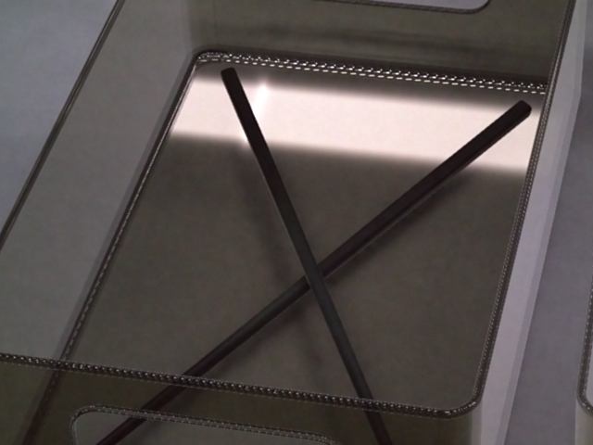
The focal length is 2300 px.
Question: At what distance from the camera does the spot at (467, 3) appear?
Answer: 91.9 centimetres

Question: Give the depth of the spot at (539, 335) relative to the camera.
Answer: 76.7 centimetres

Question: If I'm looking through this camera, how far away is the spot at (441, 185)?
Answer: 82.0 centimetres

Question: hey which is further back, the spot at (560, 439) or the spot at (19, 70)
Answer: The spot at (19, 70)

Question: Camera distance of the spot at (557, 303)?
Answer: 77.9 centimetres

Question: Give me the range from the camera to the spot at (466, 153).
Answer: 82.7 centimetres

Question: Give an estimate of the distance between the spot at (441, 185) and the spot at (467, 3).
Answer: 12.5 centimetres

